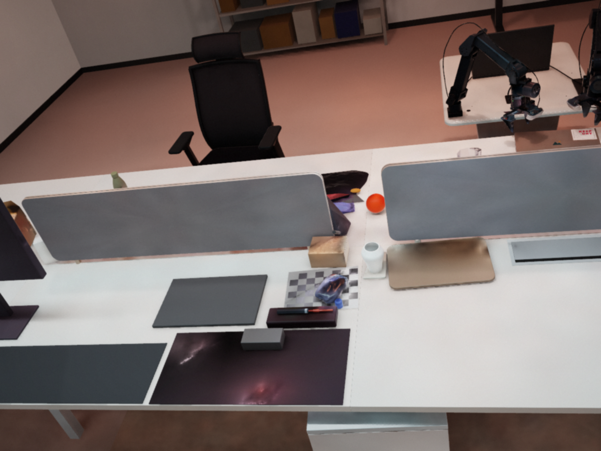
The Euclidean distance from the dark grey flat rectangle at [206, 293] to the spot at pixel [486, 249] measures 1.00 m.
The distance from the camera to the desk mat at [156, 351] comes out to 1.95 m.
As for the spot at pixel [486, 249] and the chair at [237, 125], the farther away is the chair at [237, 125].
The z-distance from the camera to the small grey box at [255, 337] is 1.86 m.
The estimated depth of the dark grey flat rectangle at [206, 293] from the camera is 2.12 m.
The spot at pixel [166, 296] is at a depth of 2.14 m.
